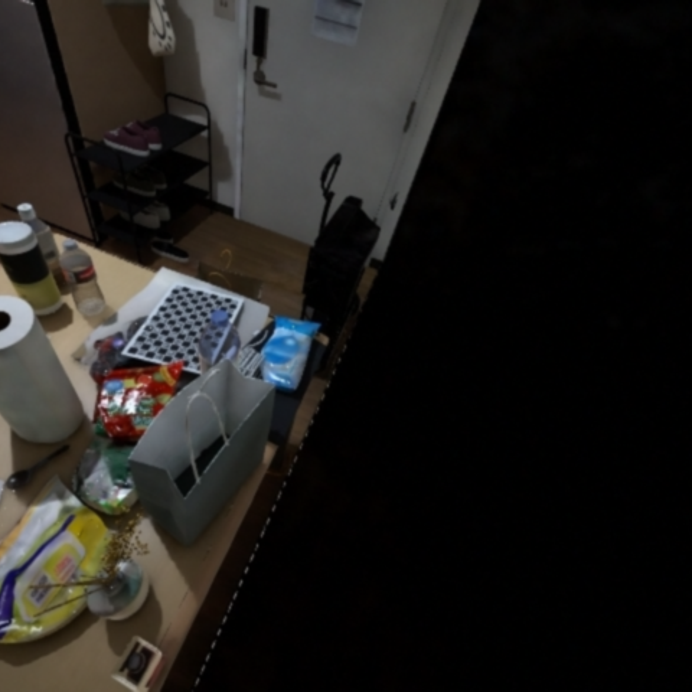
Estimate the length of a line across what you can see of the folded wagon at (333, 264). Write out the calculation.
Physical span ≈ 21.8 cm
Edges: (307, 260), (364, 269)
Span in the image = sqrt((364 - 307)^2 + (269 - 260)^2) = 58 px
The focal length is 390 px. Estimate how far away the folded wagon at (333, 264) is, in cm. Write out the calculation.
Distance = focal length * physical span / span in the image = 390 * 21.8 / 58 = 146.6 cm
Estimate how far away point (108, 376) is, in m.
0.817
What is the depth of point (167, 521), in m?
0.667
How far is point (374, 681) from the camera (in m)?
1.193
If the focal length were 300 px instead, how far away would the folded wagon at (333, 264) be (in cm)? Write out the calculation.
Distance = focal length * physical span / span in the image = 300 * 21.8 / 58 = 112.8 cm
